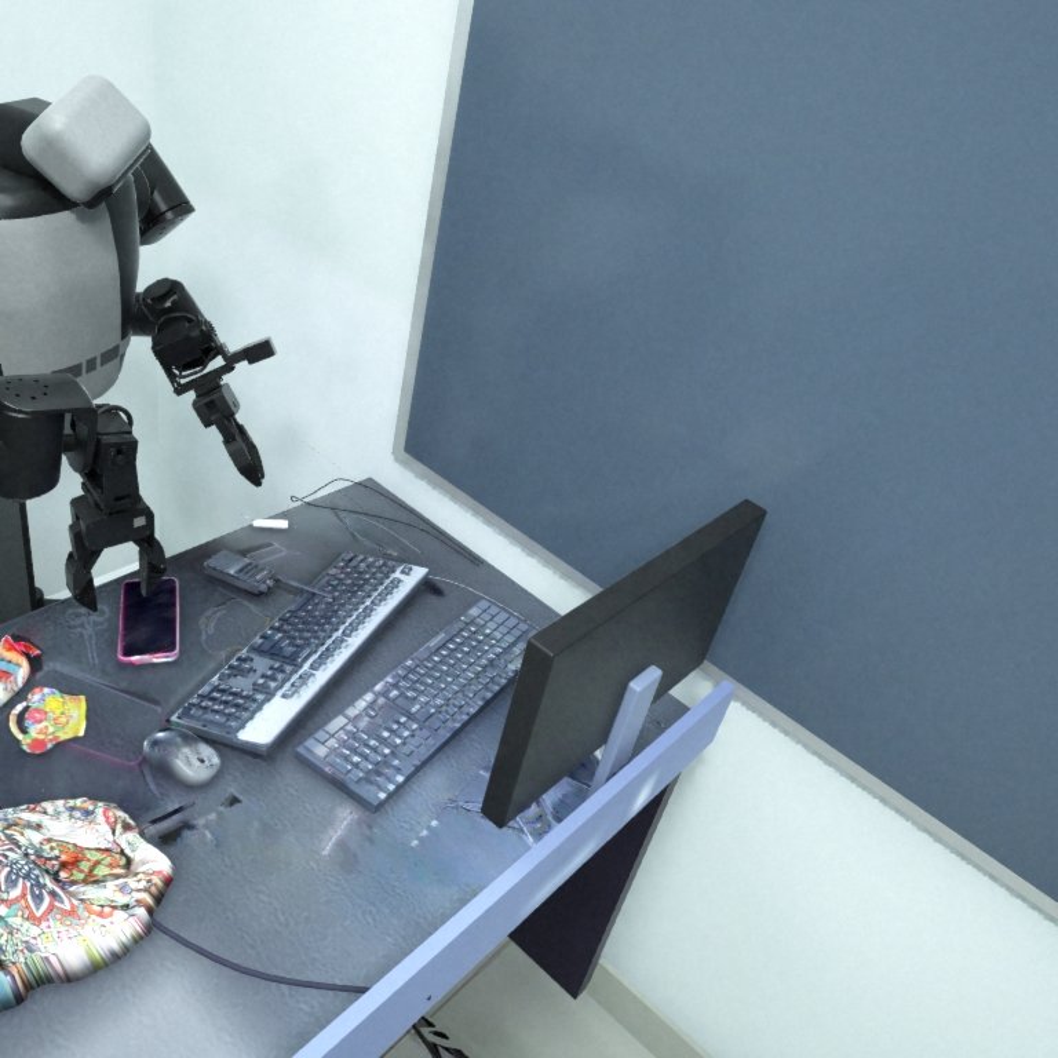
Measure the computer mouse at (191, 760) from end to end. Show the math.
Physical size ≈ 10.2 cm
Endpoints: (149, 735), (216, 775)
Size in pixels = √((216 - 149)² + (775 - 735)²) = 78 px
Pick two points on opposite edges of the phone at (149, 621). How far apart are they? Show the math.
Physical size ≈ 8.2 cm
Endpoints: (120, 621), (178, 621)
Size in pixels = 178 - 120 = 58 px
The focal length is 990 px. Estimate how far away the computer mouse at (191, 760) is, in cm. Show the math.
Depth = focal length · physical size / size in pixels = 990 · 10.2 / 78 = 129.5 cm
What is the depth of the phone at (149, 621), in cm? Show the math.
Depth = focal length · physical size / size in pixels = 990 · 8.2 / 58 = 140.0 cm
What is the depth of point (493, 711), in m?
1.479
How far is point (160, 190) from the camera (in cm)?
152.6
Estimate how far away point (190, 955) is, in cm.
109.0
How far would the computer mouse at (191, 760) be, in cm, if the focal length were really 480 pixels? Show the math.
Depth = focal length · physical size / size in pixels = 480 · 10.2 / 78 = 62.8 cm
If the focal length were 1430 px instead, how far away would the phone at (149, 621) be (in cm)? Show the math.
Depth = focal length · physical size / size in pixels = 1430 · 8.2 / 58 = 202.2 cm
